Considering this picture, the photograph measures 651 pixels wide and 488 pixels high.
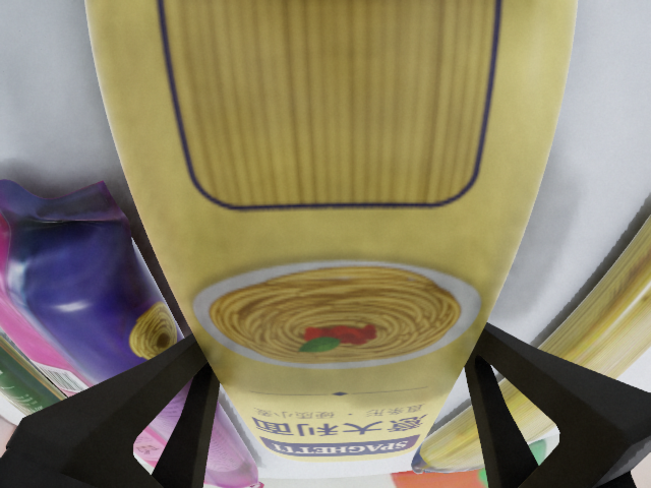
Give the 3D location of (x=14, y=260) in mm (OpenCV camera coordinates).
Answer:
(-93, 5, 70)

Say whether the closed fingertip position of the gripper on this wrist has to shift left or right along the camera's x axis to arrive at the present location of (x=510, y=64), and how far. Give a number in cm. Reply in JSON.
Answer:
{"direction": "right", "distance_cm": 2.0}

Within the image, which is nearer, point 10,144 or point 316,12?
point 316,12

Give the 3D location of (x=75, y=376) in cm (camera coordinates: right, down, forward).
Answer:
(-10.4, 5.5, 10.5)

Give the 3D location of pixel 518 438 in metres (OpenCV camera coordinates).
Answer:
(0.060, 0.061, 0.081)

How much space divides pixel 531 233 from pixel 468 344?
43 millimetres

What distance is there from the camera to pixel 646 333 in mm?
97

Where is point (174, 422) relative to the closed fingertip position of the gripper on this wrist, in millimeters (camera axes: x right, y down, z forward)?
(-75, 49, 13)

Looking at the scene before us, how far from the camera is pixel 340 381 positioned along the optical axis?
0.294 feet

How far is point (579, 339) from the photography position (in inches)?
4.17

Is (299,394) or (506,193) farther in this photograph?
(299,394)

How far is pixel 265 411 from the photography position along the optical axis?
10.5 centimetres

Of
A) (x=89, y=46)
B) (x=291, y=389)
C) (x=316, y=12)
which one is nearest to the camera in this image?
(x=316, y=12)

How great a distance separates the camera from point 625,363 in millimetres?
110

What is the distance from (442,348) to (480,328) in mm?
12

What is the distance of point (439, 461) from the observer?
17.6cm

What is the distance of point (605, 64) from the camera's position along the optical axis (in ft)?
0.19

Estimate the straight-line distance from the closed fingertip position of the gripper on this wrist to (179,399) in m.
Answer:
0.07

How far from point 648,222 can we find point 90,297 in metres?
0.19

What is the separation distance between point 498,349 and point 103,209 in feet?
0.37

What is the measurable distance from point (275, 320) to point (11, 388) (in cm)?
22.9

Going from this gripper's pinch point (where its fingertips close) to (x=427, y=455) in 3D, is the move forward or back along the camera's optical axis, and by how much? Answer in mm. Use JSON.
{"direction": "forward", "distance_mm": 69}

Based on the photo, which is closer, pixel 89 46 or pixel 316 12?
pixel 316 12

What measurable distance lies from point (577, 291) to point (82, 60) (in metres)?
0.19

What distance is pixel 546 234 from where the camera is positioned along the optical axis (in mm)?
95

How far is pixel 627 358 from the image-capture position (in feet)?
0.35

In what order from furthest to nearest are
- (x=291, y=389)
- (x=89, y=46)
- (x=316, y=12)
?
(x=291, y=389) > (x=89, y=46) > (x=316, y=12)
